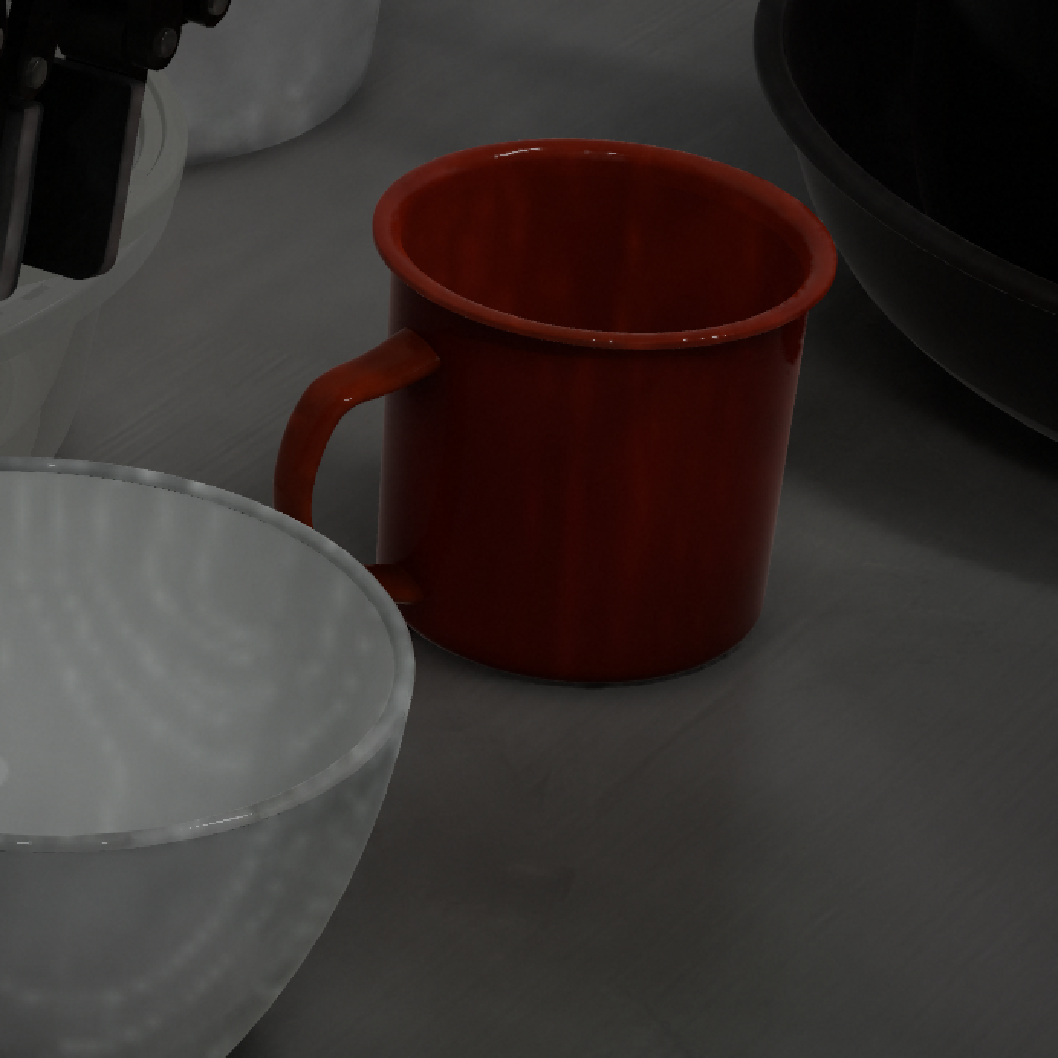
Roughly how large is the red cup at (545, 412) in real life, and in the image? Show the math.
Actual size ≈ 11.4 cm
Edges: (490, 668), (605, 139)
Apparent size = √((605 − 490)² + (668 − 139)²) = 541 px
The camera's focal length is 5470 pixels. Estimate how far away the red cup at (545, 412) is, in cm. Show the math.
Depth = focal length × actual size / apparent size = 5470 × 11.4 / 541 = 115.3 cm
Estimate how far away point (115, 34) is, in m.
0.967
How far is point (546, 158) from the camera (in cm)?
110.8
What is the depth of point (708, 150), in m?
1.303
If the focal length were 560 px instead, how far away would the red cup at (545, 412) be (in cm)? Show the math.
Depth = focal length × actual size / apparent size = 560 × 11.4 / 541 = 11.8 cm
